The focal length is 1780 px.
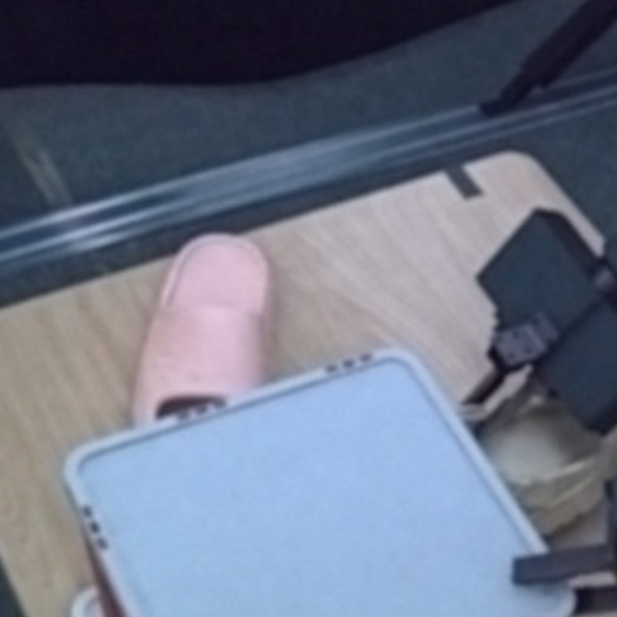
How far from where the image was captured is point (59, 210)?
2482 millimetres

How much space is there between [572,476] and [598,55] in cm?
159.5

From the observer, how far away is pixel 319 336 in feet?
4.891

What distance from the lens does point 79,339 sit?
57.99 inches

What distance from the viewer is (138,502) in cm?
114.9

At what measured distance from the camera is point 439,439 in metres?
1.198

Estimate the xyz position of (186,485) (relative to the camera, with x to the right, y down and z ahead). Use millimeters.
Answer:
(-79, 113, 1160)

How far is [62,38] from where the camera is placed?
2574 mm

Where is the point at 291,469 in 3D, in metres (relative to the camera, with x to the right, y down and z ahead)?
(-0.011, 0.105, 1.173)

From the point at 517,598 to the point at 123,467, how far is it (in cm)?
26.7

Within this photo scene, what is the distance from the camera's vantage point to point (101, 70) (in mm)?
2623

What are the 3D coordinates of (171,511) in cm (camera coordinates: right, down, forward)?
(-8.7, 12.8, 114.5)

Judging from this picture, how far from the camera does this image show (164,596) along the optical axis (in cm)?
110.1

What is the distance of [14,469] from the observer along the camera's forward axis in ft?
4.518
